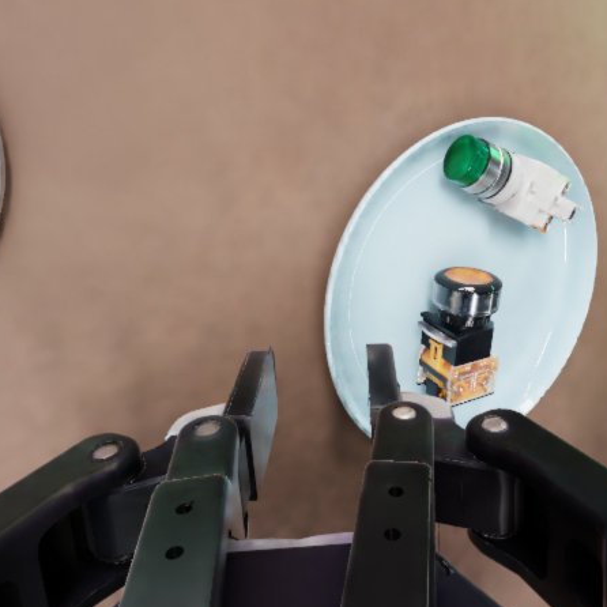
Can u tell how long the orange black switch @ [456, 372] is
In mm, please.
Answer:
About 72 millimeters
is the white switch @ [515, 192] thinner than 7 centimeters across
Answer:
Yep
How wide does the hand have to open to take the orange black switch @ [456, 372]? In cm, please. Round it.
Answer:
About 4 centimeters
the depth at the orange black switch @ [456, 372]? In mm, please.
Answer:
About 284 millimeters
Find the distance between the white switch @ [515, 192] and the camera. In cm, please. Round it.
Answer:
About 28 centimeters
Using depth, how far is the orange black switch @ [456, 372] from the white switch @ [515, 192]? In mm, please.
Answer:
About 95 millimeters
